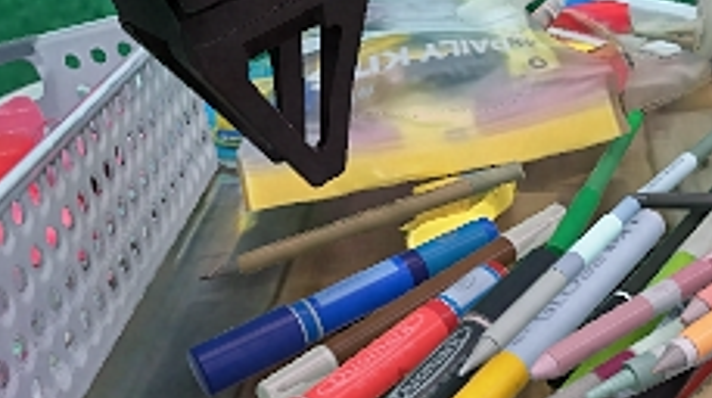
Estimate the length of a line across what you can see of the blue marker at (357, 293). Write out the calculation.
Real size: about 13.6 cm
Edges: (194, 375), (493, 226)
Size in pixels = sqrt((493 - 194)^2 + (375 - 226)^2) = 334 px
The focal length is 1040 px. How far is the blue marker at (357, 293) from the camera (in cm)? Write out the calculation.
Distance = focal length * real size / size in pixels = 1040 * 13.6 / 334 = 42.3 cm
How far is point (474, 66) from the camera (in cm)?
50.7
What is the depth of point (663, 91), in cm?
54.8
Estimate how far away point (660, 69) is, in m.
0.56
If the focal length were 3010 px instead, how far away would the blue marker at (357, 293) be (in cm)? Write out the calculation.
Distance = focal length * real size / size in pixels = 3010 * 13.6 / 334 = 122.6 cm
